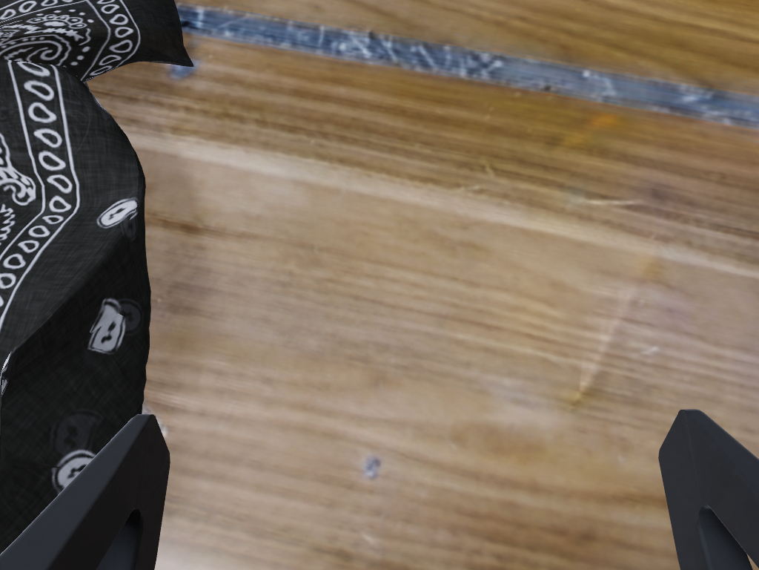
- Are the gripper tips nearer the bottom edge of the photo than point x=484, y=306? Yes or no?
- Yes.
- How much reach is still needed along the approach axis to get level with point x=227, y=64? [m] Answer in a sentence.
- The fingertips would draw level with point x=227, y=64 after a forward move of 0.254 m.
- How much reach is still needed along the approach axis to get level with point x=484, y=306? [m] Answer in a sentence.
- The fingertips would draw level with point x=484, y=306 after a forward move of 0.132 m.
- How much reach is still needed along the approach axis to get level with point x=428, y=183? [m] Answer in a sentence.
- The fingertips would draw level with point x=428, y=183 after a forward move of 0.189 m.
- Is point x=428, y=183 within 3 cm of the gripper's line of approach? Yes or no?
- no
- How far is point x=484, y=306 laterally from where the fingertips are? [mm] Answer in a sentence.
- For the fingers to line up with point x=484, y=306, the hand should shift 39 mm to the right.
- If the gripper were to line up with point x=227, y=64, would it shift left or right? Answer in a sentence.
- Relative to my fingers, point x=227, y=64 is on my left.
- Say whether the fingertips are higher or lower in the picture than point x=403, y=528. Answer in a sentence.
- In the picture, the fingertips appear higher than point x=403, y=528.
